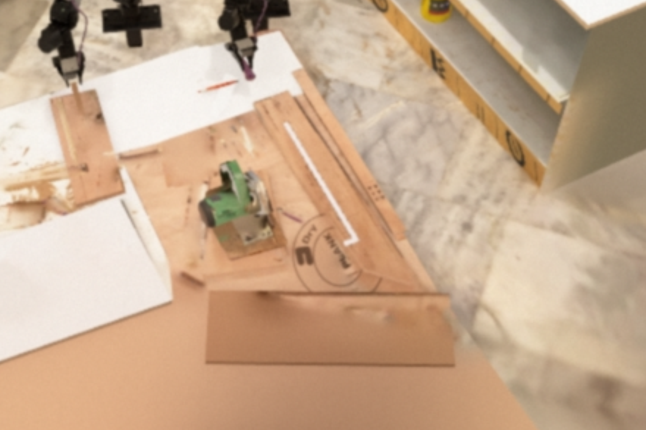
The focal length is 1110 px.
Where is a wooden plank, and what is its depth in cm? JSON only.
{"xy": [388, 266], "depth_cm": 337.0}
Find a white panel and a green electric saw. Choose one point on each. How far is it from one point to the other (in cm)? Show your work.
White panel: pixel (38, 275), depth ≈ 336.5 cm
Green electric saw: pixel (232, 203), depth ≈ 336.5 cm
Offset across the image ≈ 62.4 cm
Depth offset = 336.5 − 336.5 = 0.0 cm
Straight-line distance = √(offset across the image² + depth offset²) = √(62.4² + 0.0²) = 62.4 cm
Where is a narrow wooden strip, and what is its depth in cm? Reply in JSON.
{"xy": [369, 187], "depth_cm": 355.1}
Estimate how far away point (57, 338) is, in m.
3.24
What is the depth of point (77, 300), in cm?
331.5
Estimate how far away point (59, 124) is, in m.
3.69
